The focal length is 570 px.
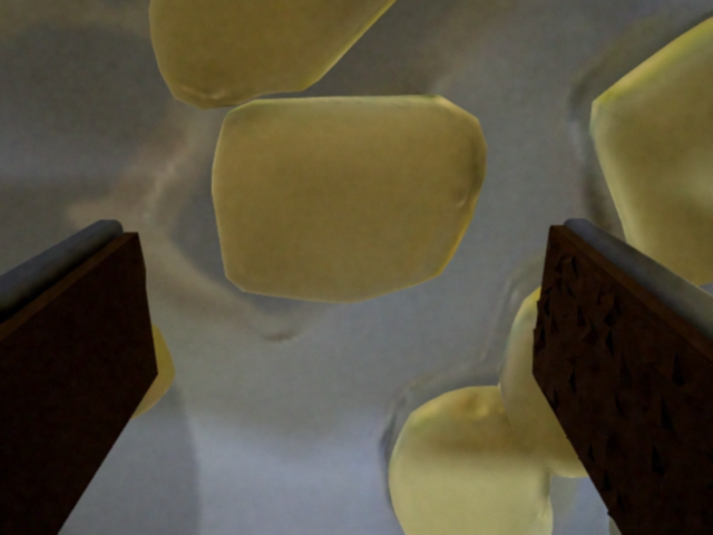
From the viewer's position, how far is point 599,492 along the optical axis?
67mm

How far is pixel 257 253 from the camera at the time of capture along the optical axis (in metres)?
0.10

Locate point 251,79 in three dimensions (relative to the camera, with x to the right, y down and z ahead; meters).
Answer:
(-0.016, -0.028, 0.084)

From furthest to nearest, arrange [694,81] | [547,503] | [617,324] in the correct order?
[547,503]
[694,81]
[617,324]

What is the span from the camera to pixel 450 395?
12.7 cm

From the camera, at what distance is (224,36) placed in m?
0.08

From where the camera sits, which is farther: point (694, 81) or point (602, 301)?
point (694, 81)

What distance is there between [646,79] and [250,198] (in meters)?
0.07

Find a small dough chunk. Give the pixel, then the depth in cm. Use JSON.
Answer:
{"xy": [394, 210], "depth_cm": 9.1}

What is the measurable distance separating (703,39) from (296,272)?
7.4cm

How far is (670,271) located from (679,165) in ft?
0.11

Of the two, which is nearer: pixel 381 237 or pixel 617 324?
pixel 617 324

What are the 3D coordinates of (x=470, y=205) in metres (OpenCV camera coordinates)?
(0.019, -0.010, 0.096)

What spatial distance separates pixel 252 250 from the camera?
95 millimetres

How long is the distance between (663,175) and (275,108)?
0.06 m

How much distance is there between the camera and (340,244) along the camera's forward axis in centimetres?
9.4

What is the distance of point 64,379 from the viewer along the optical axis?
0.06 meters

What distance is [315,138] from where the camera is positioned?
0.09m
